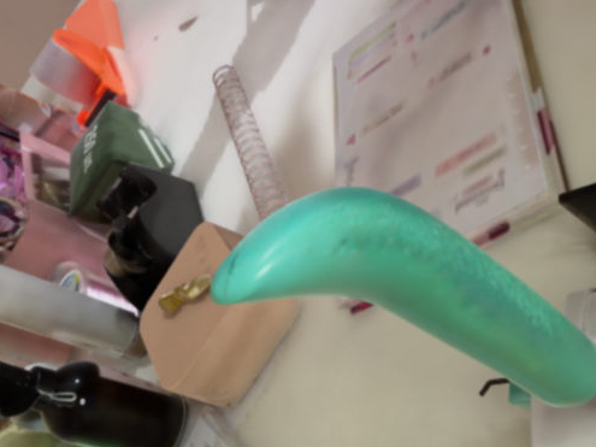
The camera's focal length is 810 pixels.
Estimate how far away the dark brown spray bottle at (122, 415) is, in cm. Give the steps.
True size ≈ 8.9 cm
Endpoints: (54, 393), (180, 435)
Size in the image = √((180 - 54)² + (435 - 393)²) = 133 px
Distance from the camera = focal length × true size / size in the image = 810 × 8.9 / 133 = 54.2 cm
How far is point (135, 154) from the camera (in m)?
0.752
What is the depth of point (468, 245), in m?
0.184
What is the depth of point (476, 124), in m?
0.466
